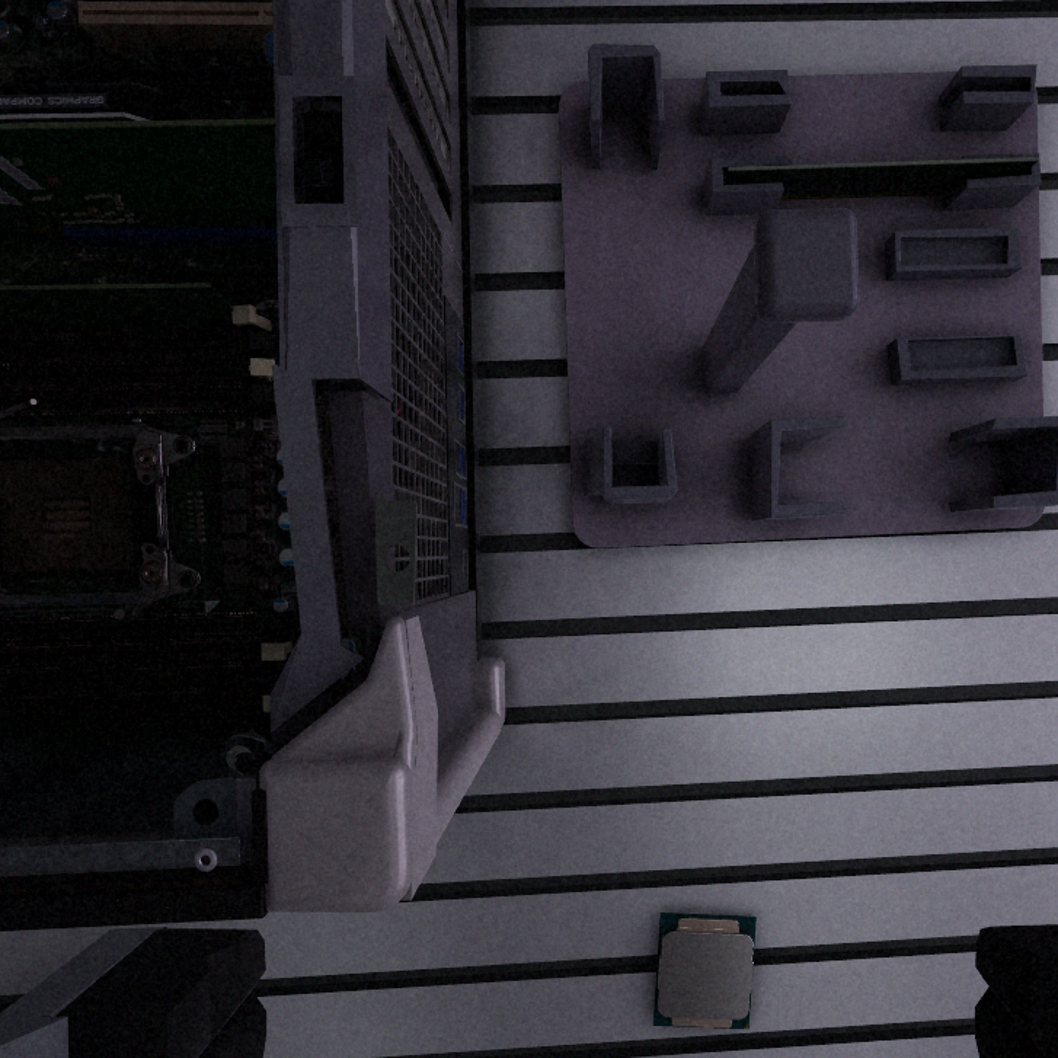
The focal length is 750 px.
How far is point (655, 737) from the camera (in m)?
0.350
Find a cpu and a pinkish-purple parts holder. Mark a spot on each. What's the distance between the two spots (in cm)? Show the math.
Cpu: at (689, 990), depth ≈ 34.7 cm
Pinkish-purple parts holder: at (889, 411), depth ≈ 34.7 cm
Gap across the image ≈ 28.5 cm
Depth gap = 34.7 - 34.7 = 0.0 cm
Straight-line distance = √(gap across the image² + depth gap²) = √(28.5² + 0.0²) = 28.5 cm
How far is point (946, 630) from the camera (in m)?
0.355
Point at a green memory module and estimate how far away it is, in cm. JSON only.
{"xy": [882, 185], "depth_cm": 33.1}
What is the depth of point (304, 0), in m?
0.169
